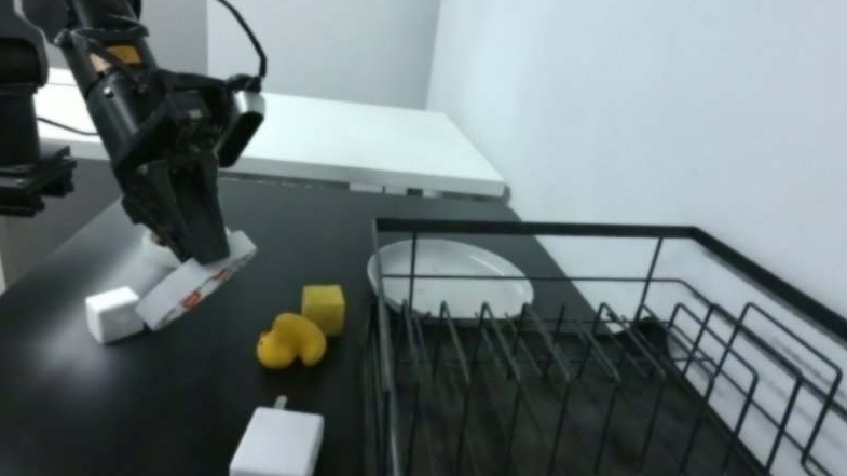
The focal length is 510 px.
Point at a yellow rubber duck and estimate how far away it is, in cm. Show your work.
Location: (300, 342)
Edges: (259, 343), (324, 336)
Apparent span = √((324 - 259)² + (343 - 336)²) = 65 px
Actual span ≈ 5.2 cm
Distance = focal length · actual span / apparent span = 510 · 5.2 / 65 = 40.8 cm
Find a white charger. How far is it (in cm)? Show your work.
Location: (288, 456)
Edges: (241, 439), (316, 459)
Apparent span = √((316 - 241)² + (459 - 439)²) = 78 px
Actual span ≈ 4.8 cm
Distance = focal length · actual span / apparent span = 510 · 4.8 / 78 = 31.4 cm
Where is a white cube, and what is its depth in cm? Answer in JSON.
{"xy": [106, 310], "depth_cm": 41.0}
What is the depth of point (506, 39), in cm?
107.6
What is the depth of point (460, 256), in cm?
64.9
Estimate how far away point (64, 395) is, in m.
0.36
